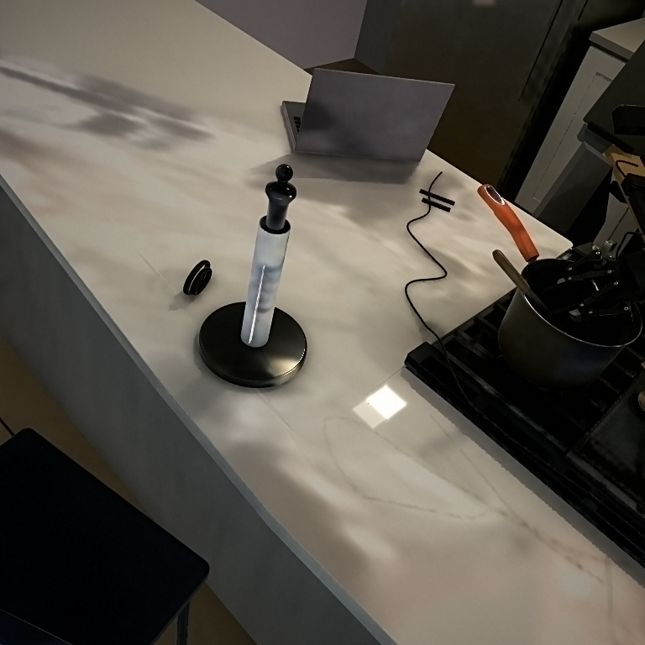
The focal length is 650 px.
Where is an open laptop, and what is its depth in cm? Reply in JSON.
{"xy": [360, 125], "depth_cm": 139.5}
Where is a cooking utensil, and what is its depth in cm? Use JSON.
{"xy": [507, 267], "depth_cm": 92.4}
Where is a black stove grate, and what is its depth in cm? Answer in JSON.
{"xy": [560, 412], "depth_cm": 99.2}
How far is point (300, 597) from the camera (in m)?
1.275
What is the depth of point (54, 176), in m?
1.202
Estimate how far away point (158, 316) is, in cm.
100.9
